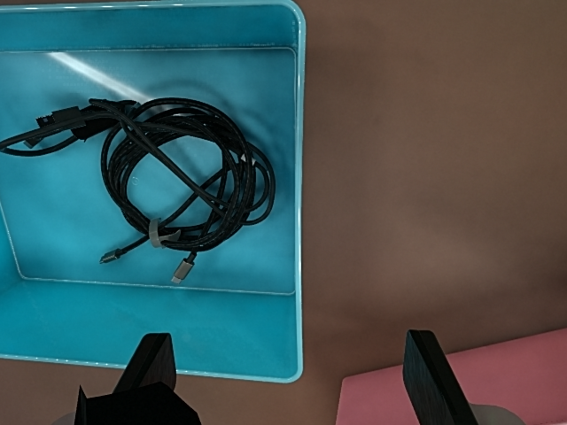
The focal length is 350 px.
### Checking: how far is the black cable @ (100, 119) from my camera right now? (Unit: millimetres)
298 mm

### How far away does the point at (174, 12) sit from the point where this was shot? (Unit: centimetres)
19 cm

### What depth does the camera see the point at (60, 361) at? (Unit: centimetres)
28 cm

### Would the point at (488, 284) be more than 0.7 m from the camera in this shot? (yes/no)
no

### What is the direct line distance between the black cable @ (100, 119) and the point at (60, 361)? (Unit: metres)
0.19 m

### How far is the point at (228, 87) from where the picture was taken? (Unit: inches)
11 in

